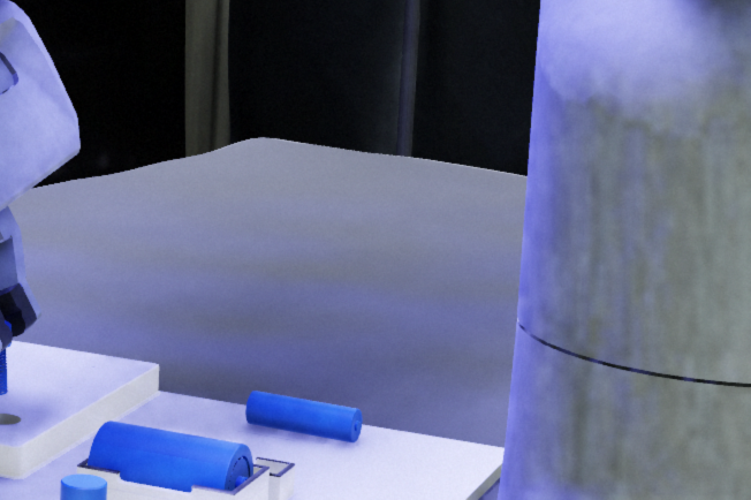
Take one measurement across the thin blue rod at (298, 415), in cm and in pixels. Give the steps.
Real size: about 5.1 cm
Edge pixels: (246, 406), (361, 427)
Size in pixels = sqrt((361 - 246)^2 + (427 - 406)^2) = 117 px
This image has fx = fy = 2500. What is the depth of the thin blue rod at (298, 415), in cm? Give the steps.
Depth = focal length * real size / size in pixels = 2500 * 5.1 / 117 = 109.0 cm
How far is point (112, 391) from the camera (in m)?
1.104
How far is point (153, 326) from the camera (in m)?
1.297
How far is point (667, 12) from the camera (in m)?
0.683
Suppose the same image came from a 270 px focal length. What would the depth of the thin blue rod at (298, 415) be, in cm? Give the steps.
Depth = focal length * real size / size in pixels = 270 * 5.1 / 117 = 11.8 cm
